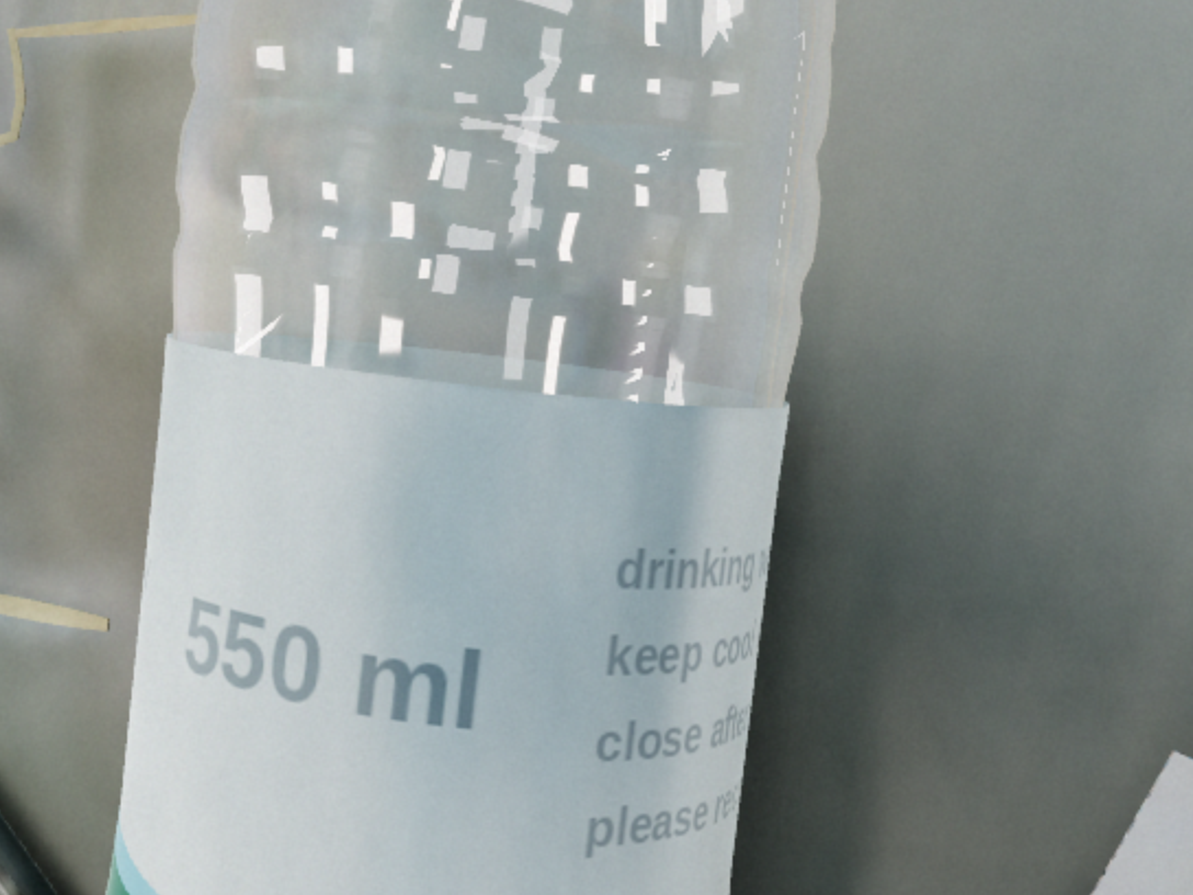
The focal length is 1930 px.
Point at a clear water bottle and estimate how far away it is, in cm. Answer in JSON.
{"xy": [426, 200], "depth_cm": 16.0}
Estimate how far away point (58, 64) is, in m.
0.24
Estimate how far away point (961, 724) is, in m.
0.20
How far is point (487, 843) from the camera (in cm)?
16.4
